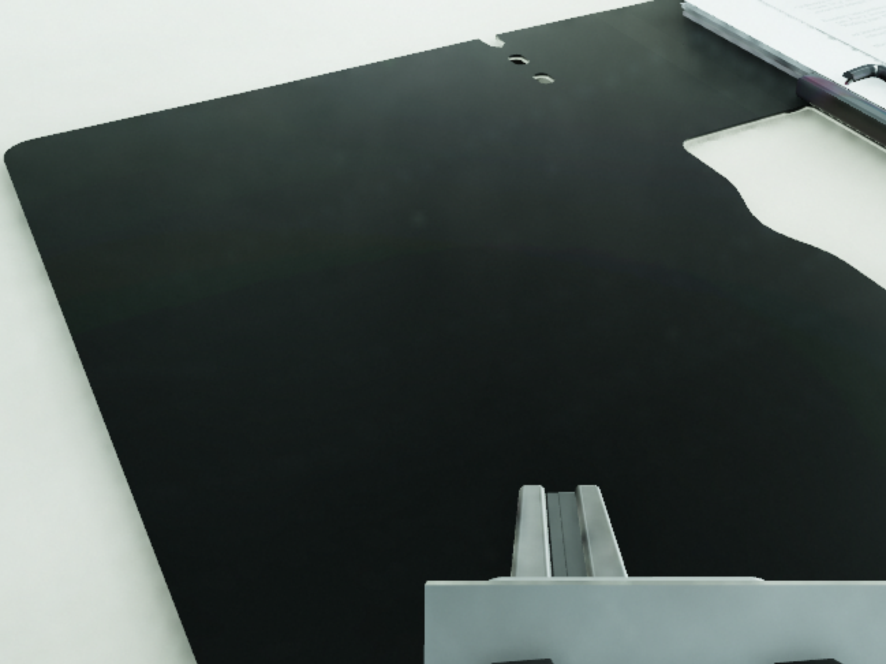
Prompt: Across and up/down, how far is pixel (859, 249) from where the TCP is pointing (cm)? Answer in JSON. Use signs: + is left and down.
Response: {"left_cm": -9.6, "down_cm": -2.6}

Prompt: Compute the lateral displacement of pixel (108, 545) from the center of the fingertips. I need it in cm. Answer in JSON. Count left as positive.
Response: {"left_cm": 9.4}

